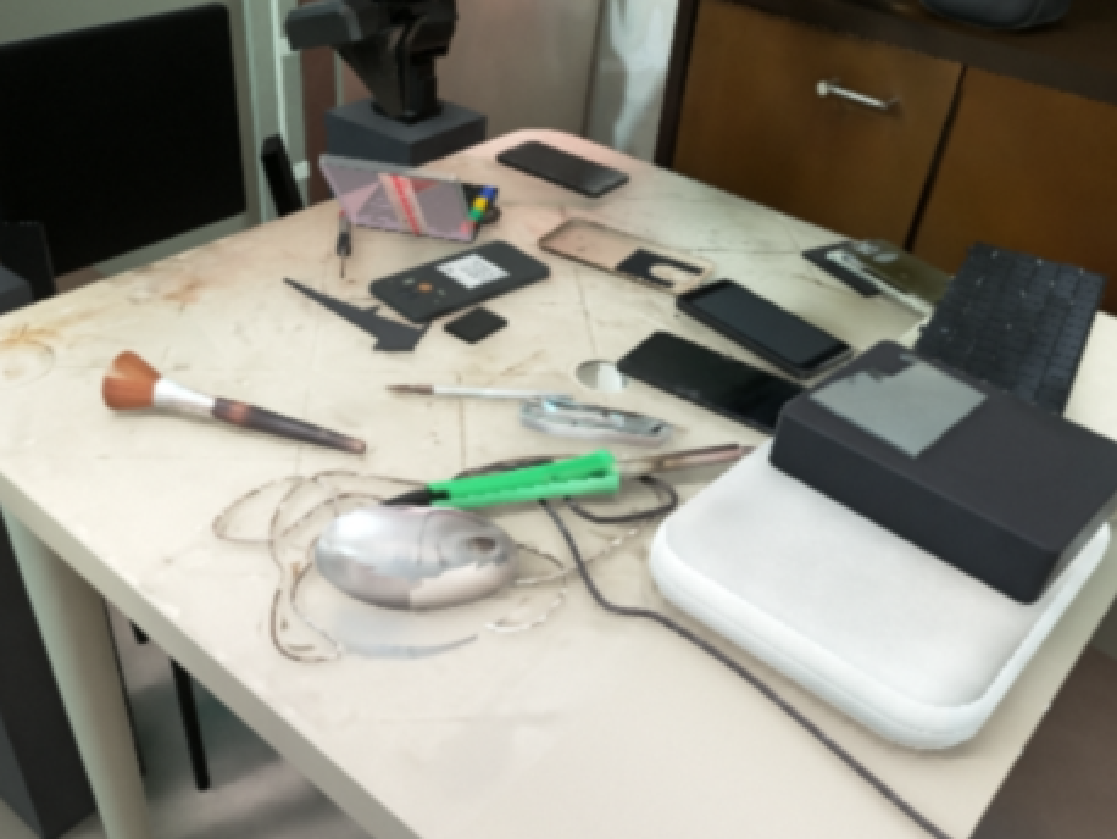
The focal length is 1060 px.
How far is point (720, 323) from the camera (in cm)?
91.7
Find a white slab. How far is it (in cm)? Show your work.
Pixel: (852, 623)
Opposite edges: (653, 544), (1040, 643)
Apparent span = √((1040 - 653)² + (643 - 544)²) = 399 px
Real span ≈ 22.6 cm
Depth = focal length · real span / apparent span = 1060 · 22.6 / 399 = 60.0 cm
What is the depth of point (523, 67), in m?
1.639
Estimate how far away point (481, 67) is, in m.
1.568
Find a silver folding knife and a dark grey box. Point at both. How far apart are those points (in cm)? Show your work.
Silver folding knife: pixel (625, 423), depth ≈ 79.1 cm
Dark grey box: pixel (1013, 496), depth ≈ 62.3 cm
Difference across the image ≈ 21.5 cm
Depth difference = 79.1 - 62.3 = 16.8 cm
Total distance = √(difference across the image² + depth difference²) = √(21.5² + 16.8²) = 27.3 cm
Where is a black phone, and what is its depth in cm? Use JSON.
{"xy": [708, 379], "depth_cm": 85.2}
